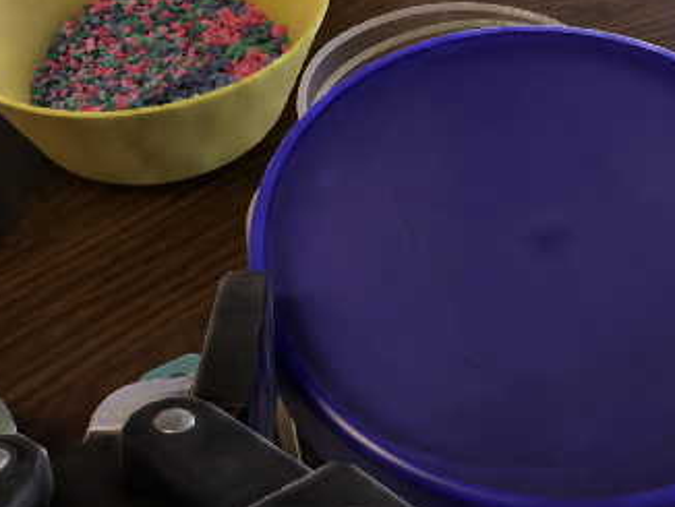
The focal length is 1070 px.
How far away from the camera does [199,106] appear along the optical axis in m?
0.437

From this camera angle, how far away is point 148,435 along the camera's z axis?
0.369ft

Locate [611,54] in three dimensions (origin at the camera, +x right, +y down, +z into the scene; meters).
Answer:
(0.049, -0.035, 0.188)

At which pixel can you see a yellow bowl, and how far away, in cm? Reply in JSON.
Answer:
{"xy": [90, 141], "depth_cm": 45.1}

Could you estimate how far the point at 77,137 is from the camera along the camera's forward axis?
0.449 metres

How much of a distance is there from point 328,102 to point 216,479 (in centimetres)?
9.2

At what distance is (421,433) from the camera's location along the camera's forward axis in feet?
0.490

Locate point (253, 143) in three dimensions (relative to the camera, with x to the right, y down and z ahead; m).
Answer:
(-0.039, -0.052, 0.499)

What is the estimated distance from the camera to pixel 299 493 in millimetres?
96

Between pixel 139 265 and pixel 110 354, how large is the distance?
0.049 metres

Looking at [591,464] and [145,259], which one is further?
[145,259]

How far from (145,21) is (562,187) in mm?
409

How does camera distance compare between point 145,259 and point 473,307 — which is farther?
point 145,259

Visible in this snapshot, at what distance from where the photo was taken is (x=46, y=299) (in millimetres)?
450

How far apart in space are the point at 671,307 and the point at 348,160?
0.186ft

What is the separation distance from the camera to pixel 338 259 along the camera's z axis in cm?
16.6

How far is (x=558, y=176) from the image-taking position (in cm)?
17.3
